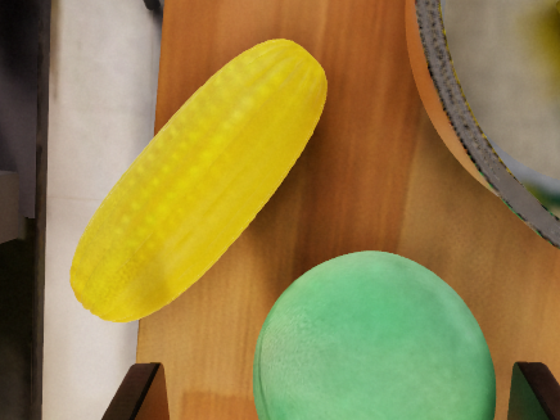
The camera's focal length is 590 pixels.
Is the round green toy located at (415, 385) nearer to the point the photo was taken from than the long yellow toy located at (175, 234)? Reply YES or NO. YES
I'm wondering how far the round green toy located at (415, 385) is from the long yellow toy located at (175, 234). 6.9 centimeters
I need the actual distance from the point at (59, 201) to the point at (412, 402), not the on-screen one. 73.7 centimeters
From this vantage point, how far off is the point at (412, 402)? 12.0 centimeters
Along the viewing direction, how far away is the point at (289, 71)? 14.6 centimeters
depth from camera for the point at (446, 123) 13.8 centimeters
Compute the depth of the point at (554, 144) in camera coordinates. 16.6 centimeters
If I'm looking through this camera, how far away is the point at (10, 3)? 72.2 centimeters
